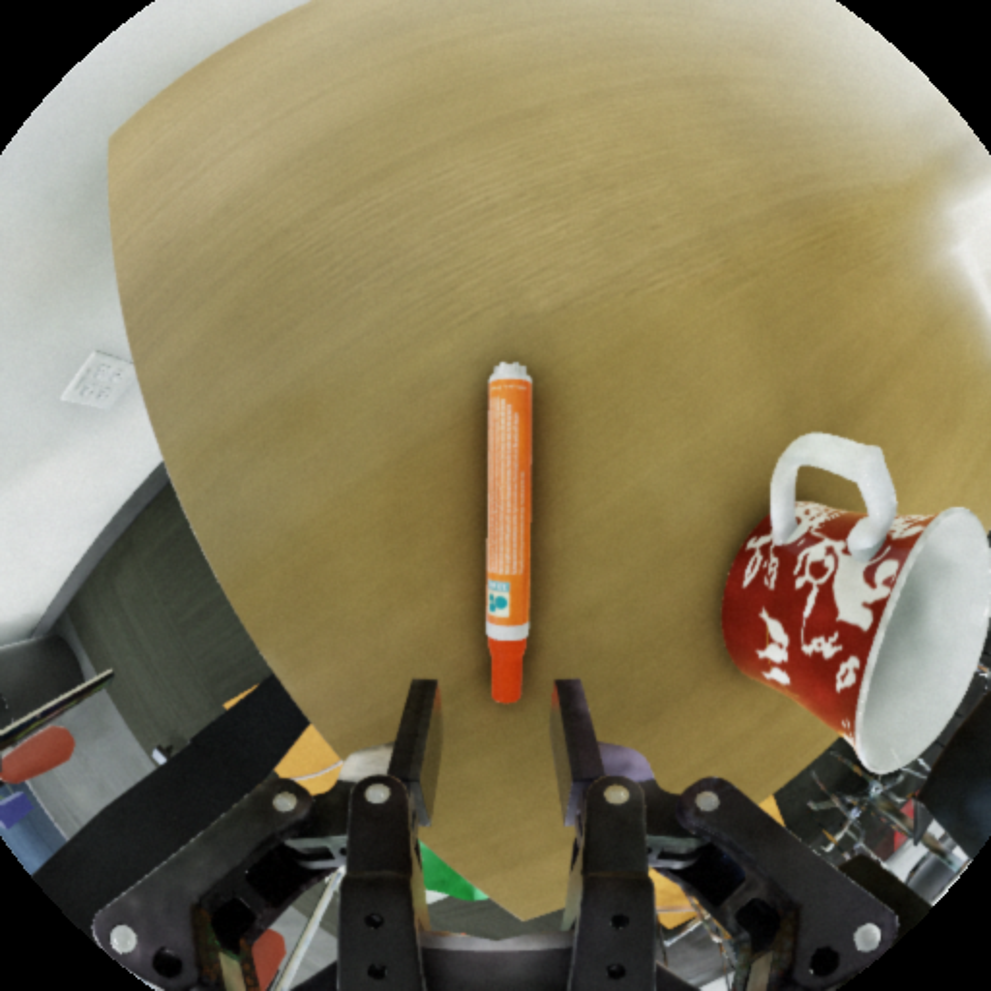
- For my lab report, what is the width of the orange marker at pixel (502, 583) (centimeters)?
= 1.5
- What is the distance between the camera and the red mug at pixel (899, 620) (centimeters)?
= 11.9
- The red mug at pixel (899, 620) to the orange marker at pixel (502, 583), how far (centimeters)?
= 18.7
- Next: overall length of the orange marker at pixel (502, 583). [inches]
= 4.1
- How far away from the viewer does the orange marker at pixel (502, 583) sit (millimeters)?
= 149
